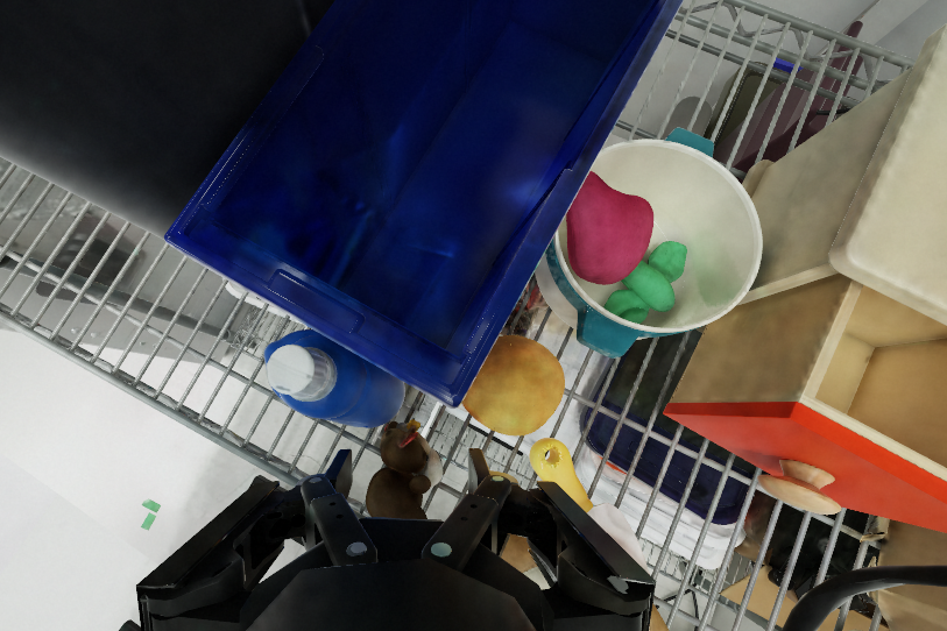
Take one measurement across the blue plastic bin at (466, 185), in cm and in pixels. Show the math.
Real span: about 13.1 cm
Edges: (303, 44), (576, 196)
Span in pixels = sqrt((576 - 303)^2 + (196 - 44)^2) = 312 px
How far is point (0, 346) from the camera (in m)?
1.03
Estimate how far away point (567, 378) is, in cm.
67.2
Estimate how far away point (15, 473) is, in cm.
97.4
